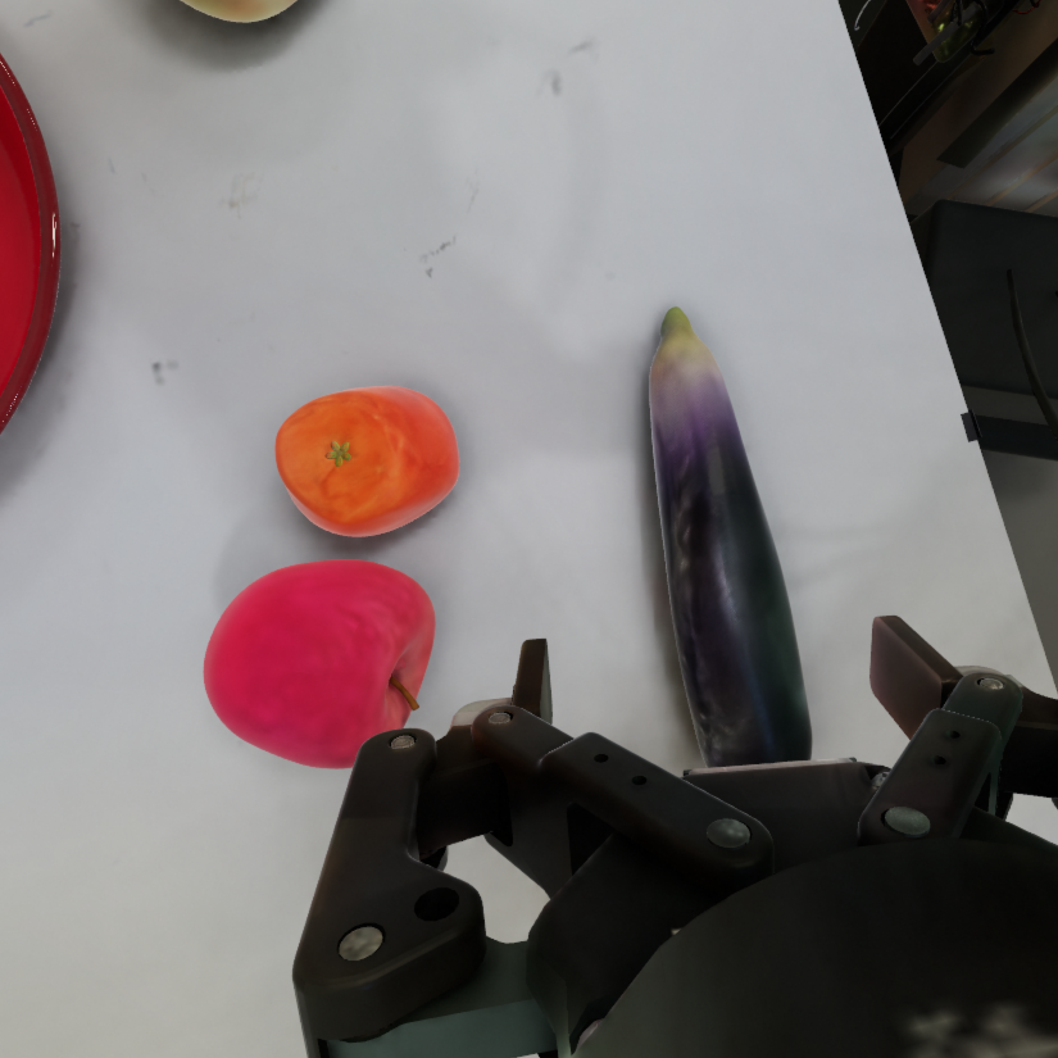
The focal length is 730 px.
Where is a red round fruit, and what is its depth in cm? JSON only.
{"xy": [290, 653], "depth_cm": 22.7}
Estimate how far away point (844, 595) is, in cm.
31.9
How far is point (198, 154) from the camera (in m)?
0.302
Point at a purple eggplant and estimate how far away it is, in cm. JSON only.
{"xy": [734, 646], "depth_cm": 27.5}
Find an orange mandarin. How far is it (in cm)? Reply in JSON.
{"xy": [390, 463], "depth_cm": 25.8}
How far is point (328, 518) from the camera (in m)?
0.261
